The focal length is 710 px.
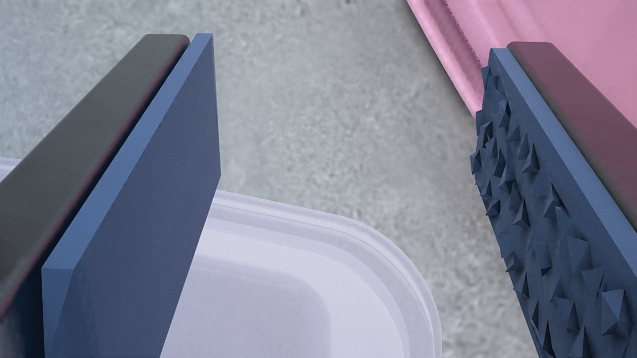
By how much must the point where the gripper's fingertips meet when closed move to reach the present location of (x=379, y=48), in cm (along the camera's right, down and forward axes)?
(1.1, -2.2, 7.5)

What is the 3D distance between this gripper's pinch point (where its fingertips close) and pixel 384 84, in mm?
77

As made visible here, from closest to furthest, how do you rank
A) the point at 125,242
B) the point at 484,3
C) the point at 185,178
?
the point at 125,242 → the point at 185,178 → the point at 484,3

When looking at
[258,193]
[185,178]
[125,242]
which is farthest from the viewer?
[258,193]

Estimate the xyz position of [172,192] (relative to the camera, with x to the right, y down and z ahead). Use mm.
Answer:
(-14, 1, 69)

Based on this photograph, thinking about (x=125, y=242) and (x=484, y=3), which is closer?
(x=125, y=242)

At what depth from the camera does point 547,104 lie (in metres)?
0.071

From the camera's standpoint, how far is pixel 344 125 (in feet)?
0.559

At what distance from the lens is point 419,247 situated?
16.9 centimetres

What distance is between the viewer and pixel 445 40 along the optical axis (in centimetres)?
15.3

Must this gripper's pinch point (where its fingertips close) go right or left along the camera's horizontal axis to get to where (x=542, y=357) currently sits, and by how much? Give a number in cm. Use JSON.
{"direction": "right", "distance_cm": 1.7}

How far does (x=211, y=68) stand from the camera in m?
0.089

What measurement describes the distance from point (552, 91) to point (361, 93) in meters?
0.098

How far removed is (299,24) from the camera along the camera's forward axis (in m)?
0.171

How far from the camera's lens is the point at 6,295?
0.137ft

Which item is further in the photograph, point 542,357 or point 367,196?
point 367,196

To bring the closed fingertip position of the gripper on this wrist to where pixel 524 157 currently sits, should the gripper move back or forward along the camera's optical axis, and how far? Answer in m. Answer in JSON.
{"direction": "back", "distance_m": 0.024}

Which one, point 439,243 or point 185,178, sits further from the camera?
point 439,243

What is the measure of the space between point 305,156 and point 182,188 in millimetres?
99

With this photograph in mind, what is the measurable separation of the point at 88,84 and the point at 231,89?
37 mm

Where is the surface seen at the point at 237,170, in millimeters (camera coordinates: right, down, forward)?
(-20, -2, 175)

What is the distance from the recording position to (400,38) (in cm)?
16.7

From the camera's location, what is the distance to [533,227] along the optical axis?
66mm

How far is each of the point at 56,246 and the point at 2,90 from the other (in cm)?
15.4

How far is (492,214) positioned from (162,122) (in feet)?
0.131

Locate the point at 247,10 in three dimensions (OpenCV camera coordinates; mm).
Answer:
(-17, -41, 172)

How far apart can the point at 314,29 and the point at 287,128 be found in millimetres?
24
